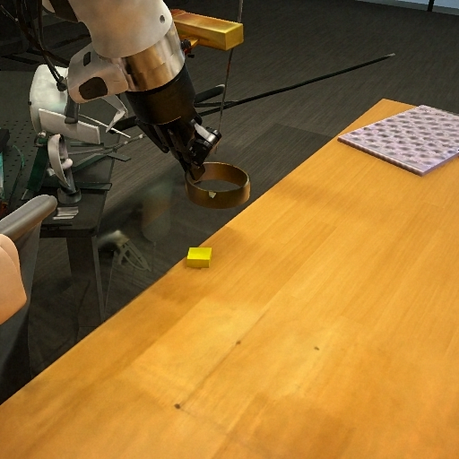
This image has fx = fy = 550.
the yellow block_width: 3.0 cm.
